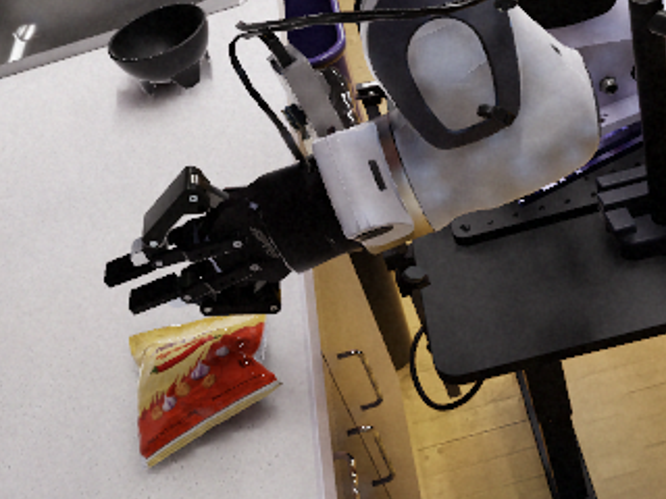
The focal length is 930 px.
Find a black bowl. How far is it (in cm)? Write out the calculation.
Position in the image: (175, 53)
Edges: (110, 57), (207, 41)
Size in pixels = sqrt((207 - 110)**2 + (57 - 41)**2) = 98 px
Physical size ~ 11.1 cm
Distance = focal length * physical size / size in pixels = 930 * 11.1 / 98 = 105.3 cm
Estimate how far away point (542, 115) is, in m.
0.58
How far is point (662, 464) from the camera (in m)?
1.54
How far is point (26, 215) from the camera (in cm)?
97.9
